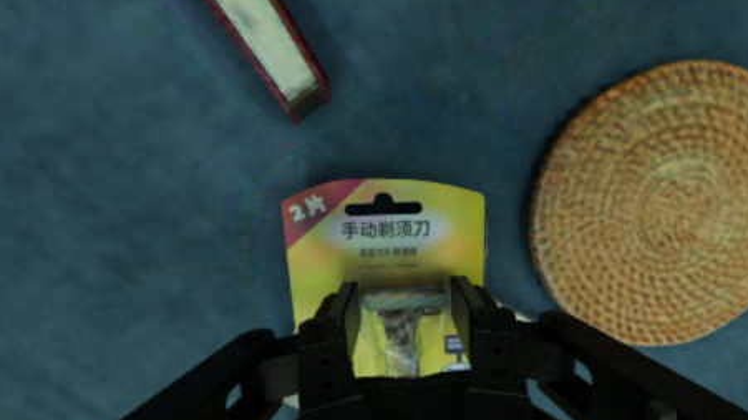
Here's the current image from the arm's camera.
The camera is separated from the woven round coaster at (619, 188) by 177 mm.
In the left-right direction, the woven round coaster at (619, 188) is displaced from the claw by 117 mm to the right.
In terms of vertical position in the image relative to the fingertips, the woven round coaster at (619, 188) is further up.
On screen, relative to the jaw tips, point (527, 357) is lower.
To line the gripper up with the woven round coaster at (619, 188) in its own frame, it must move 49 mm up.
